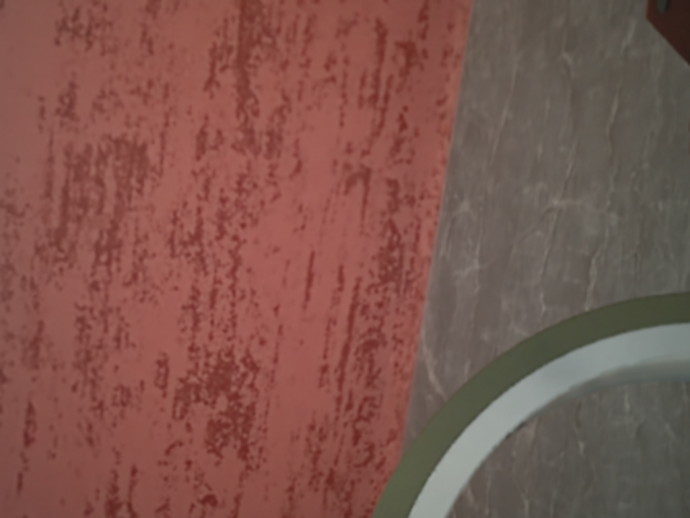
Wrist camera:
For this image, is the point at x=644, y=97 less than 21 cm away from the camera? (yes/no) No
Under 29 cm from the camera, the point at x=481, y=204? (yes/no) No
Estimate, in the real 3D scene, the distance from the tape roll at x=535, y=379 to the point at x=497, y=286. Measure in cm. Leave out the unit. 40.0
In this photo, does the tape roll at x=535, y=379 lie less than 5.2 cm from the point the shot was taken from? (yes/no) No
